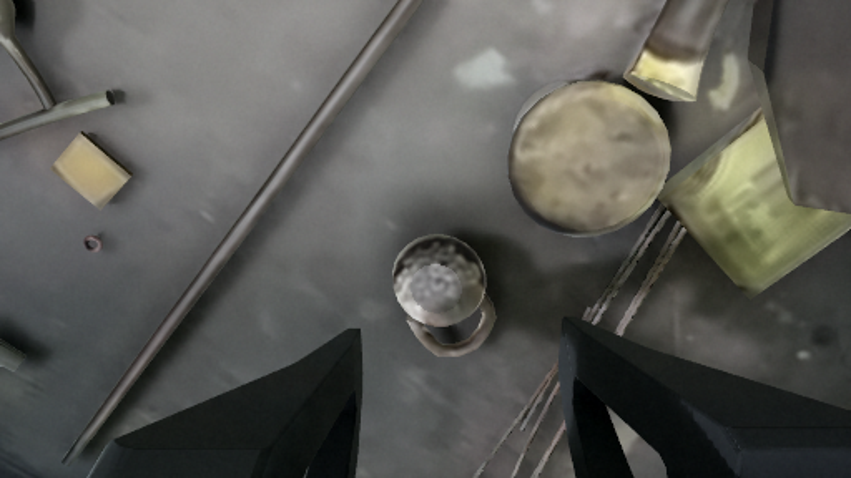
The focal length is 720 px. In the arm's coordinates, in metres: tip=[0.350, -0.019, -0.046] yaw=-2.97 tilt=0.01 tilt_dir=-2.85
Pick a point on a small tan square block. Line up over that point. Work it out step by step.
Small tan square block: pixel (107, 178)
Going straight down, the gripper lands at: (456, 311)
Error right in the image ≈ -0.080 m
Error up in the image ≈ 0.029 m
Image right, in the arm's axes = (cos(yaw), sin(yaw)) = (cos(-2.97), sin(-2.97)) = (-0.985, -0.171)
Image up, in the arm's axes = (-sin(yaw), cos(yaw)) = (0.171, -0.985)
Move = error right × image right + error up × image up = -0.080 × (-0.985, -0.171) + 0.029 × (0.171, -0.985) = (0.084, -0.015) m
Goal = tip + move = (0.350, -0.019) + (0.084, -0.015) = (0.434, -0.034) m
Distance to move = √(0.084² + (-0.015)²) = 0.085 m
Lined up before the move (within 0.02 m)? 0.085 ≥ 0.02, so no
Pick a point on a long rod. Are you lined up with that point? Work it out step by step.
Long rod: pixel (266, 193)
Going straight down, the gripper lands at: (456, 311)
Error right in the image ≈ -0.043 m
Error up in the image ≈ 0.027 m
Image right, in the arm's axes = (cos(yaw), sin(yaw)) = (cos(-2.97), sin(-2.97)) = (-0.985, -0.171)
Image up, in the arm's axes = (-sin(yaw), cos(yaw)) = (0.171, -0.985)
Move = error right × image right + error up × image up = -0.043 × (-0.985, -0.171) + 0.027 × (0.171, -0.985) = (0.047, -0.019) m
Goal = tip + move = (0.350, -0.019) + (0.047, -0.019) = (0.397, -0.038) m
Distance to move = √(0.047² + (-0.019)²) = 0.051 m
Lined up (within 0.02 m)? 0.051 ≥ 0.02, so no
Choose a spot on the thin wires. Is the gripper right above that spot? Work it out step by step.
Thin wires: pixel (649, 278)
Going straight down, the gripper lands at: (456, 311)
Error right in the image ≈ 0.048 m
Error up in the image ≈ 0.003 m
Image right, in the arm's axes = (cos(yaw), sin(yaw)) = (cos(-2.97), sin(-2.97)) = (-0.985, -0.171)
Image up, in the arm's axes = (-sin(yaw), cos(yaw)) = (0.171, -0.985)
Move = error right × image right + error up × image up = 0.048 × (-0.985, -0.171) + 0.003 × (0.171, -0.985) = (-0.047, -0.011) m
Goal = tip + move = (0.350, -0.019) + (-0.047, -0.011) = (0.303, -0.030) m
Distance to move = √((-0.047)² + (-0.011)²) = 0.048 m
Lined up (within 0.02 m)? 0.048 ≥ 0.02, so no
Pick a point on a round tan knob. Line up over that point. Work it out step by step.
Round tan knob: pixel (610, 150)
Going straight down, the gripper lands at: (456, 311)
Error right in the image ≈ 0.029 m
Error up in the image ≈ 0.043 m
Image right, in the arm's axes = (cos(yaw), sin(yaw)) = (cos(-2.97), sin(-2.97)) = (-0.985, -0.171)
Image up, in the arm's axes = (-sin(yaw), cos(yaw)) = (0.171, -0.985)
Move = error right × image right + error up × image up = 0.029 × (-0.985, -0.171) + 0.043 × (0.171, -0.985) = (-0.021, -0.047) m
Goal = tip + move = (0.350, -0.019) + (-0.021, -0.047) = (0.329, -0.066) m
Distance to move = √((-0.021)² + (-0.047)²) = 0.051 m
Lined up before the move (within 0.02 m)? 0.051 ≥ 0.02, so no
